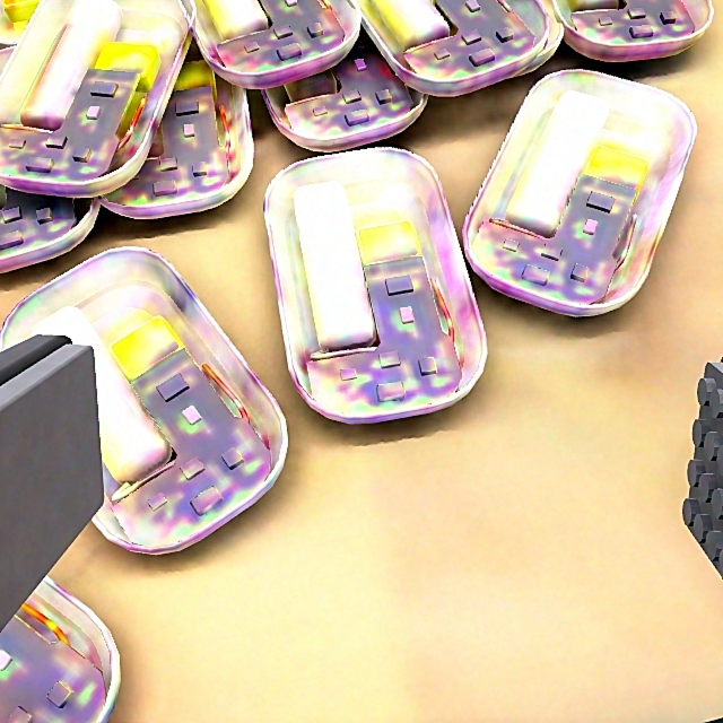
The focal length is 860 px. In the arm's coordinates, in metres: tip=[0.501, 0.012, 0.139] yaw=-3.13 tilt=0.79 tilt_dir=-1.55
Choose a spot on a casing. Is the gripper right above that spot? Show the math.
Casing: pixel (567, 141)
Where the gripper would land: (393, 607)
Gap right in the image ≈ 0.048 m
Gap up in the image ≈ 0.135 m
Image right, in the arm's axes = (cos(yaw), sin(yaw)) = (cos(-3.13), sin(-3.13)) = (-1.000, -0.012)
Image up, in the arm's axes = (-sin(yaw), cos(yaw)) = (0.012, -1.000)
Move = gap right · image right + gap up · image up = 0.048 · (-1.000, -0.012) + 0.135 · (0.012, -1.000) = (-0.046, -0.136) m
New position = tip + move = (0.501, 0.012) + (-0.046, -0.136) = (0.455, -0.124) m
Distance to move = √((-0.046)² + (-0.136)²) = 0.144 m
Lined up (within 0.02 m)? 0.144 ≥ 0.02, so no
